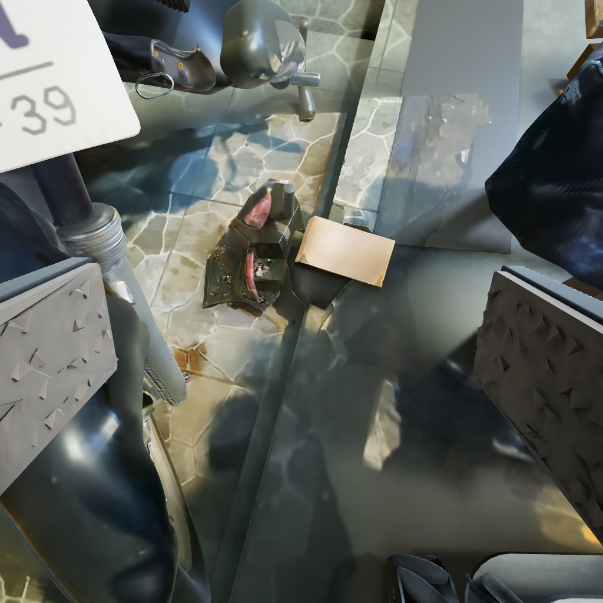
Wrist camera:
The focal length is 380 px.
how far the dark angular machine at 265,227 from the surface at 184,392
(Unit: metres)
Approximately 0.417 metres

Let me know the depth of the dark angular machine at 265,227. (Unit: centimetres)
Approximately 84.2 centimetres

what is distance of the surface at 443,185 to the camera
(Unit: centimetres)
Approximately 87.4 centimetres

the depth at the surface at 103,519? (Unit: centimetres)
Approximately 28.9 centimetres

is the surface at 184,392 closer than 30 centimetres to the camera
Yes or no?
No

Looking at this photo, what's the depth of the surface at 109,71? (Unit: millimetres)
Approximately 197 millimetres

